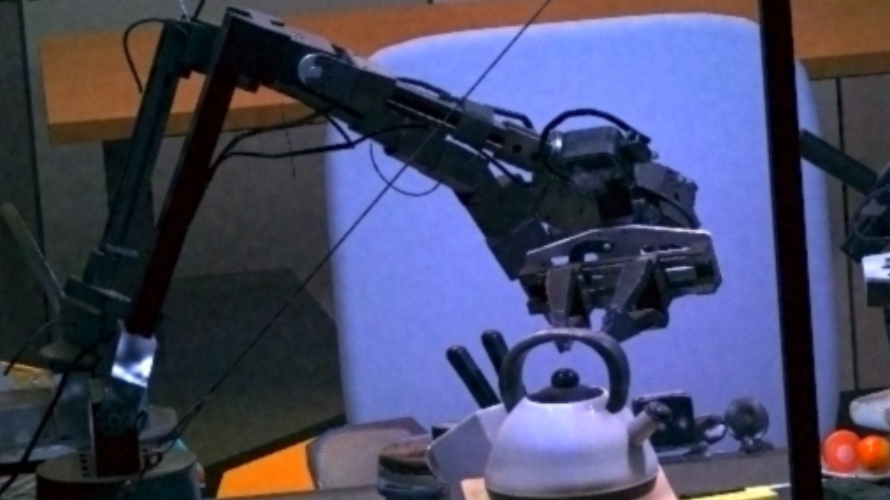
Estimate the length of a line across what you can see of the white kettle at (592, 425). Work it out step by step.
Real size ≈ 10.8 cm
Opposite edges: (507, 412), (650, 434)
Size in pixels = √((650 - 507)² + (434 - 412)²) = 145 px
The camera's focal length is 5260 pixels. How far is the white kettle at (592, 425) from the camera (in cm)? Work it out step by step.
Distance = focal length · real size / size in pixels = 5260 · 10.8 / 145 = 391.8 cm
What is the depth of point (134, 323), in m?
3.98
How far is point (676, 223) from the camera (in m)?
3.97
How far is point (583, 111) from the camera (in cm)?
388.9
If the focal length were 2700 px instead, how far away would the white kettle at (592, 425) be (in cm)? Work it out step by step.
Distance = focal length · real size / size in pixels = 2700 · 10.8 / 145 = 201.1 cm
